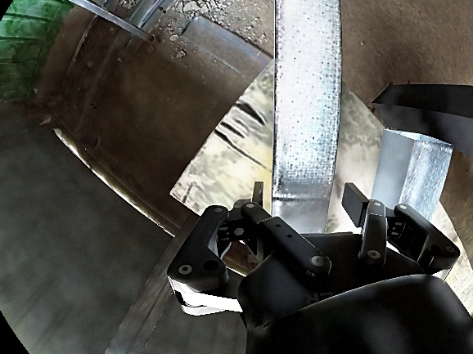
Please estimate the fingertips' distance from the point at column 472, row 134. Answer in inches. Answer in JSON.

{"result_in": 15.8}

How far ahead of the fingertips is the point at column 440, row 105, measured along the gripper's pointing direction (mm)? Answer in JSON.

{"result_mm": 212}

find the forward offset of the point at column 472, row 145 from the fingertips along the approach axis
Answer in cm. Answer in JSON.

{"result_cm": 12.3}

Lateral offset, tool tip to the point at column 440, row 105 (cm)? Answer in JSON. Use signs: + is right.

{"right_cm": 36.9}

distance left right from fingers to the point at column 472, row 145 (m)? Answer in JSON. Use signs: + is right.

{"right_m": 0.407}

